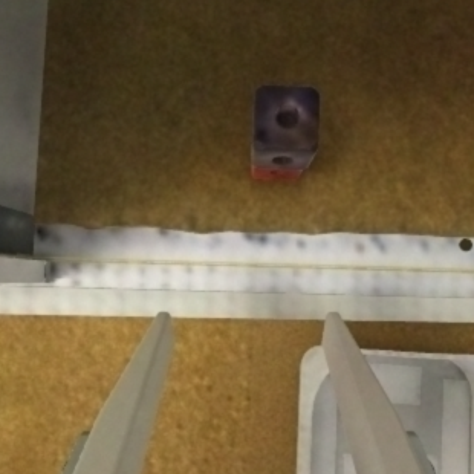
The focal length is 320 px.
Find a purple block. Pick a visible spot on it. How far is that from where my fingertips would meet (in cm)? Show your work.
Where the fingertips would meet: pixel (248, 328), depth ≈ 13.9 cm
Purple block: pixel (288, 118), depth ≈ 17.3 cm
Ahead = object depth − fingertip depth = 17.3 − 13.9 = 3.4 cm
Right of the fingertips ≈ 2.1 cm
Down from the fingertips ≈ -10.5 cm
Straight-line distance = √(ahead² + right² + down²) = √(3.4² + 2.1² + (-10.5)²) = 11.2 cm
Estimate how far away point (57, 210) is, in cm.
22.7
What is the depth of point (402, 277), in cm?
23.0
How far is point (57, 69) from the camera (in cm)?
23.3
